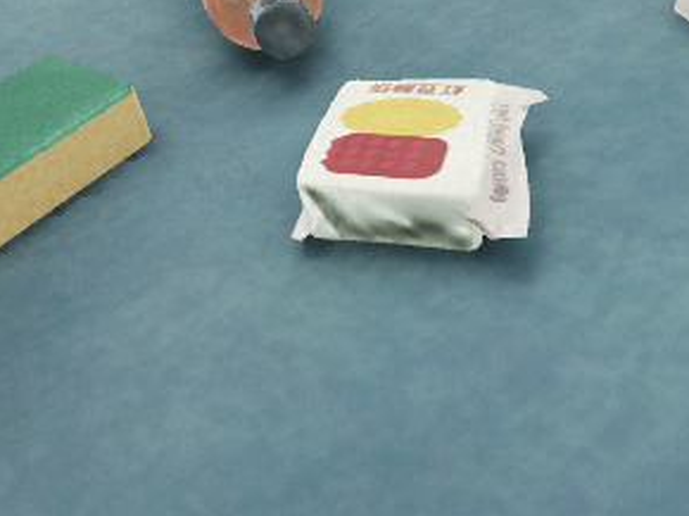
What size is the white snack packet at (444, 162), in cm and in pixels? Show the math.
Actual size ≈ 8.8 cm
Edges: (304, 154), (525, 168)
Size in pixels = √((525 - 304)² + (168 - 154)²) = 221 px
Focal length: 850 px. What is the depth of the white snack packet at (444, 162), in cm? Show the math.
Depth = focal length · actual size / size in pixels = 850 · 8.8 / 221 = 33.8 cm
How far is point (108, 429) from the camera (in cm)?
28.5
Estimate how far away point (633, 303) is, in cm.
30.3
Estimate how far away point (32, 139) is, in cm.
36.7
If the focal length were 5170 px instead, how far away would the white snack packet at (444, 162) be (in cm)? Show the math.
Depth = focal length · actual size / size in pixels = 5170 · 8.8 / 221 = 205.9 cm
